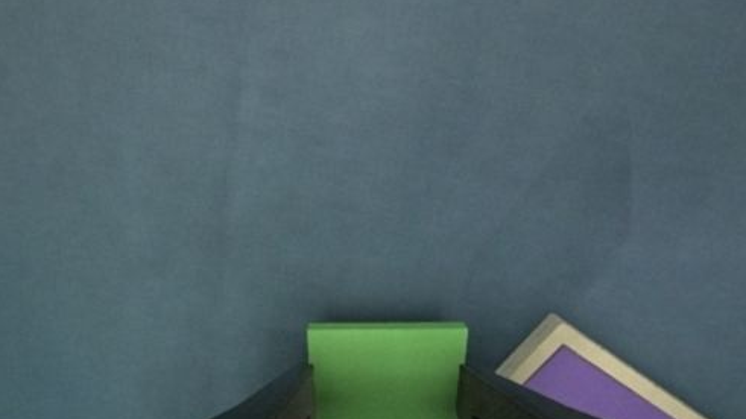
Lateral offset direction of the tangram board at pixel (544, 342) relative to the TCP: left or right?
Right.

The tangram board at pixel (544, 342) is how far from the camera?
11.1 cm.

